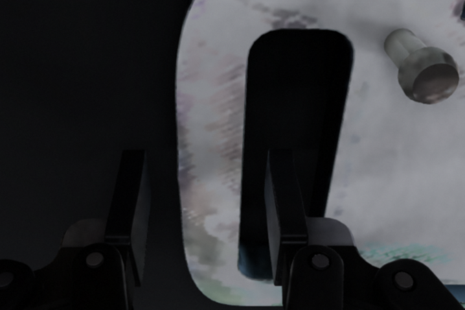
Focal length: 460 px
The spot at pixel column 60, row 32, relative to the gripper: left side or right side?
Left

From the wrist camera view, how far is the spot at pixel column 162, row 81 from the fingertips?
33 millimeters

